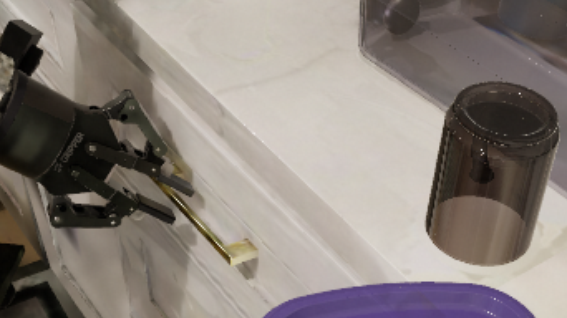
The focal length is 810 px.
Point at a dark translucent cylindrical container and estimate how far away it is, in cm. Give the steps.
Location: (503, 125)
Opposite edges: (464, 263), (513, 82)
Apparent size = √((513 - 464)² + (263 - 82)²) = 188 px
Actual size ≈ 11.4 cm
Depth = focal length × actual size / apparent size = 810 × 11.4 / 188 = 49.1 cm
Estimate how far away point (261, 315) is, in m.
0.74
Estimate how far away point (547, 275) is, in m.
0.51
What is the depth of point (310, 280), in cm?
63.3
